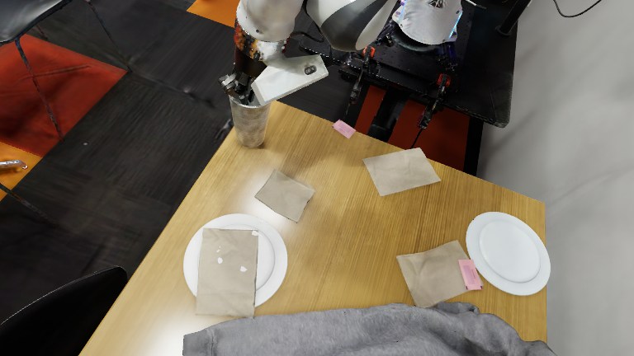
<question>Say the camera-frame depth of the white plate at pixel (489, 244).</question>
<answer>78.2 cm</answer>
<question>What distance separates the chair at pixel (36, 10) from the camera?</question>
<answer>143.4 cm</answer>
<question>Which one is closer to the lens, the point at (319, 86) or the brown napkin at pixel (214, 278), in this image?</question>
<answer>the brown napkin at pixel (214, 278)</answer>
